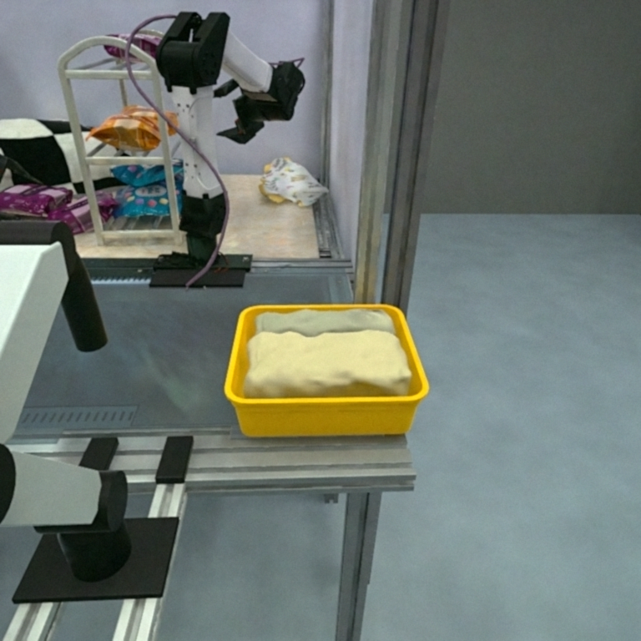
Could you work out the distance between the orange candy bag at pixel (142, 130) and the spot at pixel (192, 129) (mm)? 258
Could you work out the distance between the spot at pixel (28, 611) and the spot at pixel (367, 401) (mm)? 371
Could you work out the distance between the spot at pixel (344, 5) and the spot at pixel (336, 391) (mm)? 1013
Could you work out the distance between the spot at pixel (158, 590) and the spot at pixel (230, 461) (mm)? 160
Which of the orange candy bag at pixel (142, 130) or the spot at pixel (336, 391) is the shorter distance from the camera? spot at pixel (336, 391)
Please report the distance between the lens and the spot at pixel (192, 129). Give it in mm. 858
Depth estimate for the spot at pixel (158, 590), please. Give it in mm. 425
